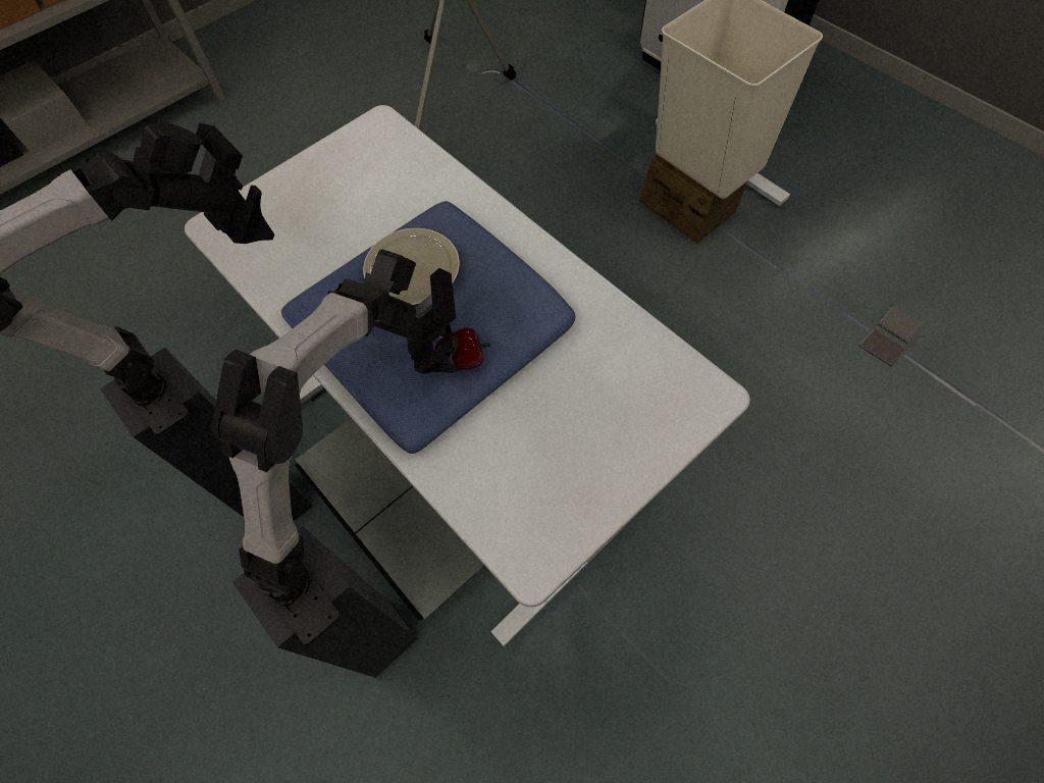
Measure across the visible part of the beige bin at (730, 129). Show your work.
Actual size ≈ 43.8 cm
Edge pixels: (660, 63), (785, 119)
Apparent size = √((785 - 660)² + (119 - 63)²) = 137 px
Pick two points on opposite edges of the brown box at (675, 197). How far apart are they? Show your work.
Actual size ≈ 35.0 cm
Edge pixels: (643, 187), (733, 215)
Apparent size = √((733 - 643)² + (215 - 187)²) = 94 px
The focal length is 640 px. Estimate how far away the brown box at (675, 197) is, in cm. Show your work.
Depth = focal length · actual size / apparent size = 640 · 35.0 / 94 = 238.3 cm
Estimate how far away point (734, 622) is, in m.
1.713
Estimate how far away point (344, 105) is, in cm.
269.4
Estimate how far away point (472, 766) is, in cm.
156.6
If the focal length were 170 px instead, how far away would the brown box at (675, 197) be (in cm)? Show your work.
Depth = focal length · actual size / apparent size = 170 · 35.0 / 94 = 63.3 cm
